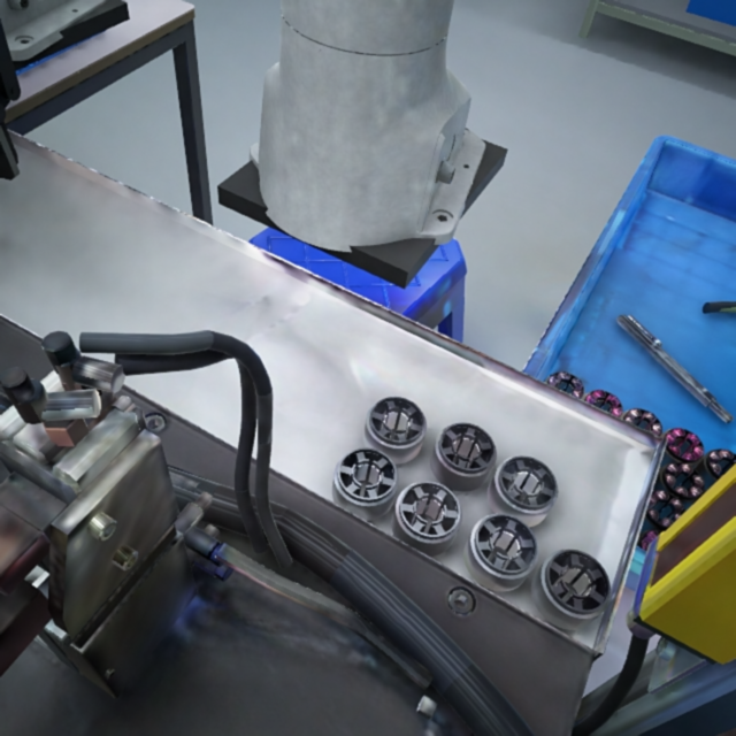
[request] For the grey stator core @ (481, 549) and pixel (15, 202), whose distance to the camera is larger?
[reply] pixel (15, 202)
[request] Give me the depth of pixel (405, 637). (in centimeters)
[reply] 28.8
[request] Guess how far the hoses @ (261, 375) is from the lens. (in centimeters)
[reply] 22.5
